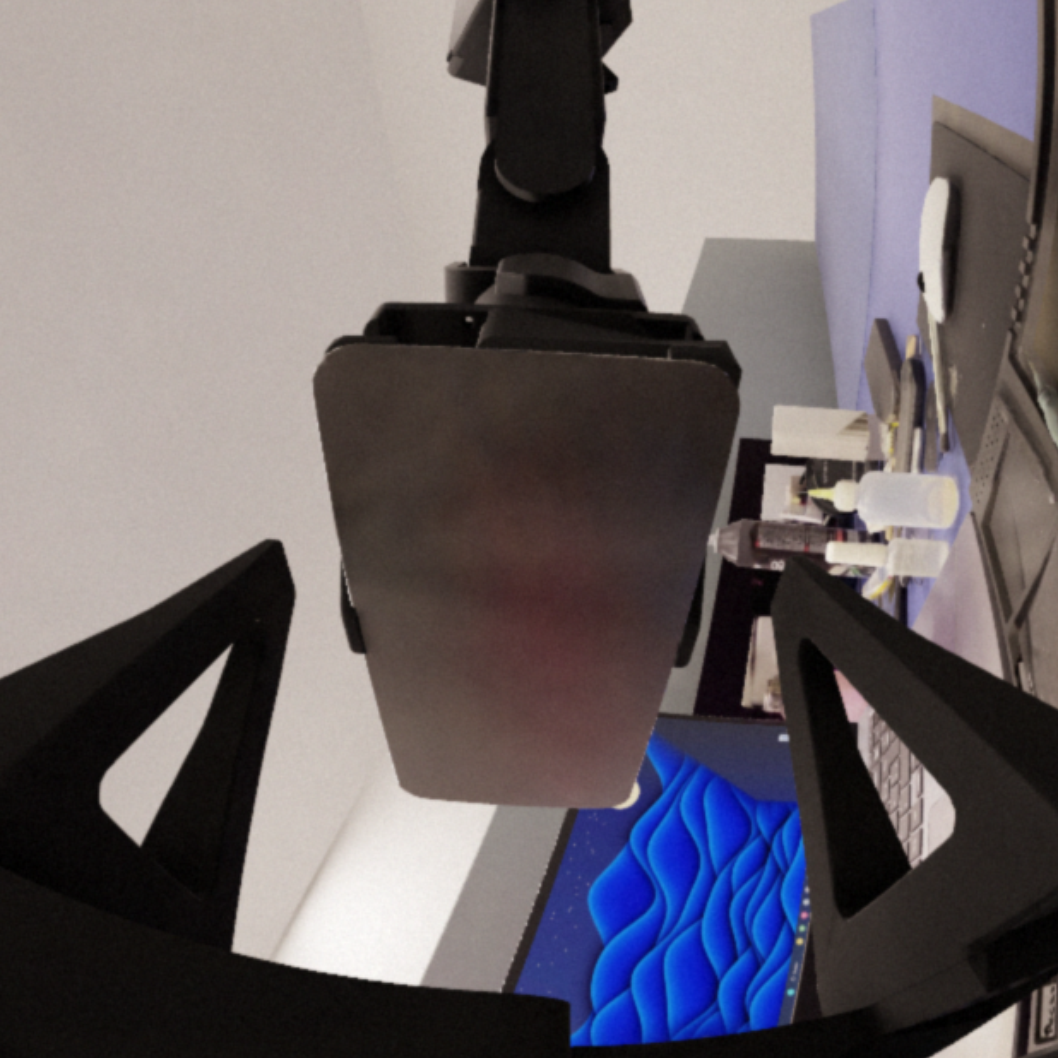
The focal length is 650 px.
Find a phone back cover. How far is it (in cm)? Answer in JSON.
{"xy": [464, 545], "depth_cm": 11.3}
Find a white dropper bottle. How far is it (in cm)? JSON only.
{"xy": [875, 495], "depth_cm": 39.2}
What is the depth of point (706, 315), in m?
1.60
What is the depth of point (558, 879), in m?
0.42
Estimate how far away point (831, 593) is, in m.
0.09
